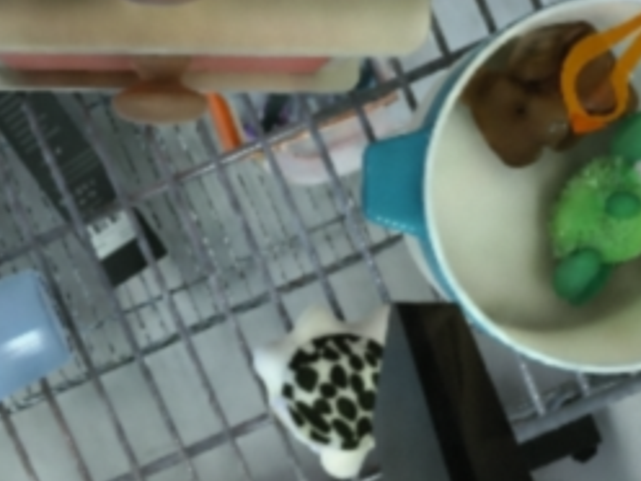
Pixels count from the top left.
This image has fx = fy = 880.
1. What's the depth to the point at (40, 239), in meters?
0.341
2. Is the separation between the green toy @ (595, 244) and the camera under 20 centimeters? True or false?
false
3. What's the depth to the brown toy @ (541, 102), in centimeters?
33.0
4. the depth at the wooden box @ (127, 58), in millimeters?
294
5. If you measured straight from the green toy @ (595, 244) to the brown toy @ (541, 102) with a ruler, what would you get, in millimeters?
58
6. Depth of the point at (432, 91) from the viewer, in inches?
13.2
